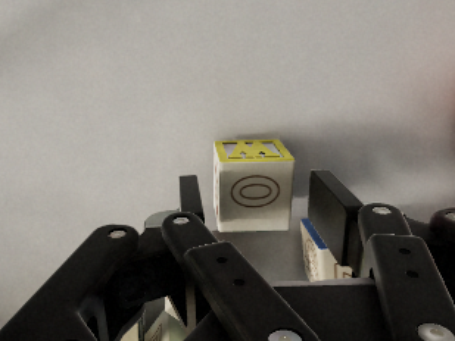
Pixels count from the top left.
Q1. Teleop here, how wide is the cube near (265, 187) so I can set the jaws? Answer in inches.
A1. 1.3 in.

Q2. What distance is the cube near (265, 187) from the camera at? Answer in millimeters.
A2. 166 mm.

